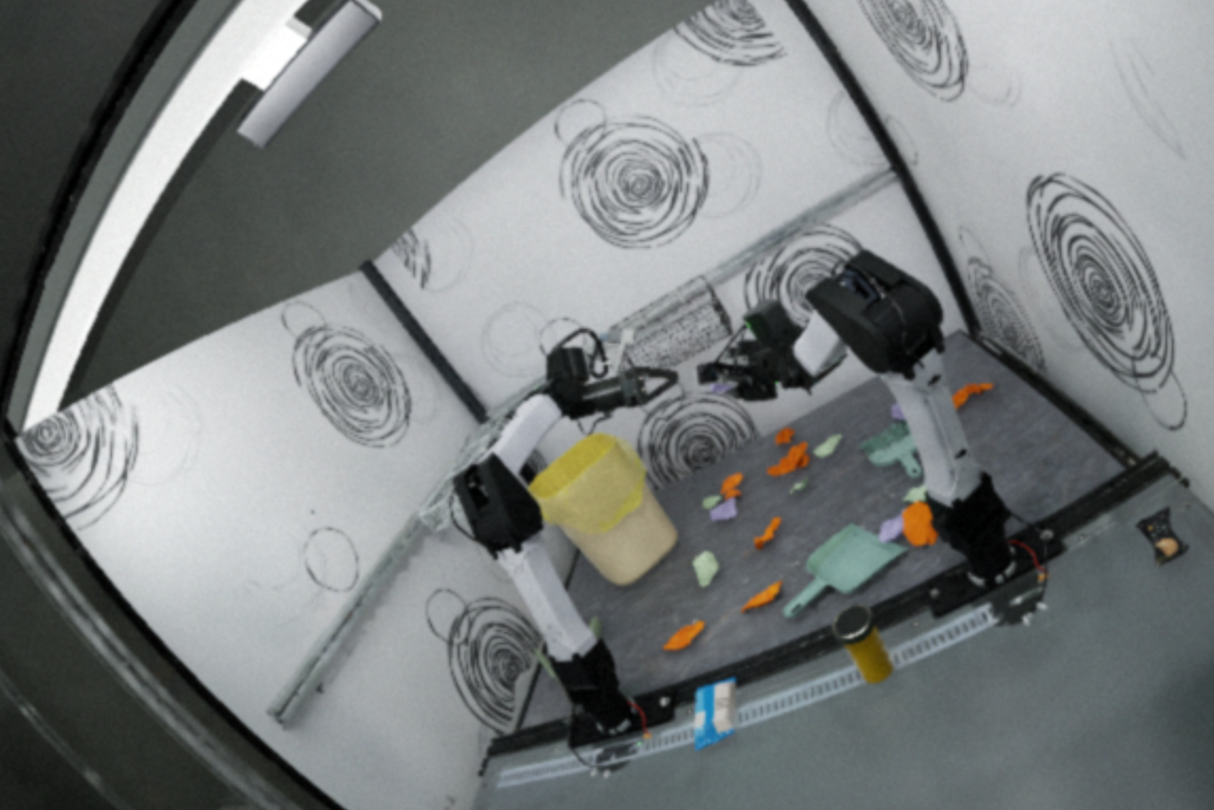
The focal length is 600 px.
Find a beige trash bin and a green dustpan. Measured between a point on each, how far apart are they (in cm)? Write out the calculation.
Beige trash bin: pixel (640, 531), depth ≈ 123.1 cm
Green dustpan: pixel (835, 565), depth ≈ 89.4 cm
Gap in the image plane ≈ 29.1 cm
Depth gap = 123.1 - 89.4 = 33.7 cm
Total distance = √(gap in the image plane² + depth gap²) = √(29.1² + 33.7²) = 44.5 cm
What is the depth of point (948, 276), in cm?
118.3
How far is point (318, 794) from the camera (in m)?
0.735
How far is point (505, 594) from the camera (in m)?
1.336
